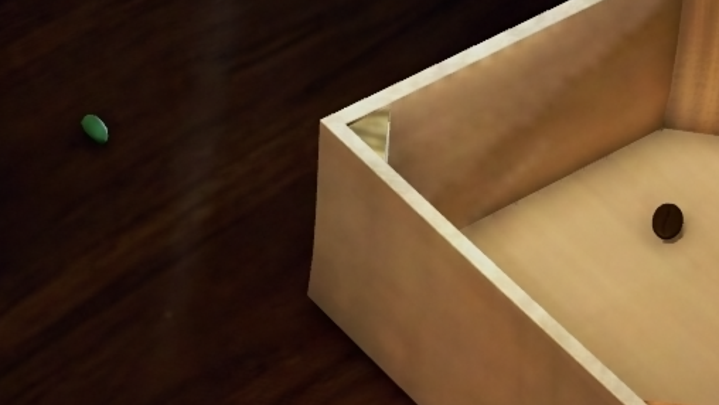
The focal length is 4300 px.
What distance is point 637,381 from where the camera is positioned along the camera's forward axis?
3.436 ft

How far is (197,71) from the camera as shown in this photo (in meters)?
1.125

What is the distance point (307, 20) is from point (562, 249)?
109 mm

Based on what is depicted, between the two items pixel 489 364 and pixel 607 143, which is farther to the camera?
pixel 607 143

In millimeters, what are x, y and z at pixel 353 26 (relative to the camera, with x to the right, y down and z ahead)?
(-2, -47, 1142)

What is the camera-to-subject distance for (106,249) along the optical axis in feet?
3.529

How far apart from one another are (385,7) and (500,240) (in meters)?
0.096

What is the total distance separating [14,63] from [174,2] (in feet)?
0.160

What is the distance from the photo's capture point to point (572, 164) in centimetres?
109.5

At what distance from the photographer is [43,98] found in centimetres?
111.5

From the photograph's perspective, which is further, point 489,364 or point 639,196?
point 639,196

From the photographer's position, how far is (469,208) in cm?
107.7

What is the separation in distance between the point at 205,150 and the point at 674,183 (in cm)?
12.0

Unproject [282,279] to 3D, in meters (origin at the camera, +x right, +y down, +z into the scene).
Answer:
(-0.019, 0.019, 1.072)

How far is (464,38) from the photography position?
3.742 ft

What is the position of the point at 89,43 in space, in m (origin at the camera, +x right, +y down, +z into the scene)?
(-0.071, -0.042, 1.131)

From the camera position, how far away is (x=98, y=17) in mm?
1138

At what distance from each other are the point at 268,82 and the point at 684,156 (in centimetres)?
11.1

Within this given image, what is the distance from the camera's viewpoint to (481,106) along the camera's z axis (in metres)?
1.052

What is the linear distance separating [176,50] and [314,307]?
10.0 cm
